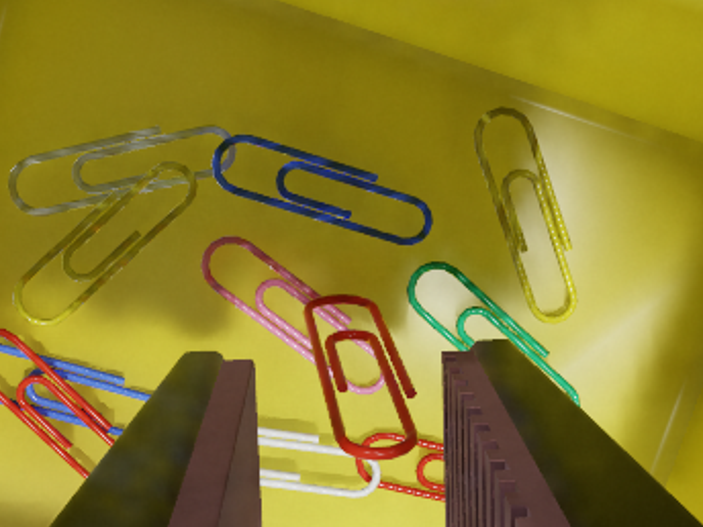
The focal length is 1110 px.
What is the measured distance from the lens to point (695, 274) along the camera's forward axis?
168 millimetres

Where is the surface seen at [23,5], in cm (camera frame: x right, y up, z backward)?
(-4.7, 3.7, -15.9)

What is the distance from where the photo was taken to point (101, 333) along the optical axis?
167 mm

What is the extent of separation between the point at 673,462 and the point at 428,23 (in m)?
0.08

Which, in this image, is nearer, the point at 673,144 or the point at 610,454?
the point at 610,454

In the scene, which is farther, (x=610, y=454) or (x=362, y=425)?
(x=362, y=425)

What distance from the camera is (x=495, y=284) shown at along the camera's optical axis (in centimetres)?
16.7

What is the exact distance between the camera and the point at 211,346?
16.8 centimetres

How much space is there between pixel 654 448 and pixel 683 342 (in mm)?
17

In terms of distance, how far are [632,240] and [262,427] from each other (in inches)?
2.46

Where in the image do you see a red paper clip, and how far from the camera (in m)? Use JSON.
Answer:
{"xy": [409, 446], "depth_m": 0.119}

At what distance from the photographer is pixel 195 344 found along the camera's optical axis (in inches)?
6.60

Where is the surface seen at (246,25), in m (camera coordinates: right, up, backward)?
(-0.015, 0.035, -0.160)

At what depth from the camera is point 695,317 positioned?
0.556 feet

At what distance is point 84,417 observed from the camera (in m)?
0.16

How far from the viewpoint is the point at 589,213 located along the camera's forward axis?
0.545 ft
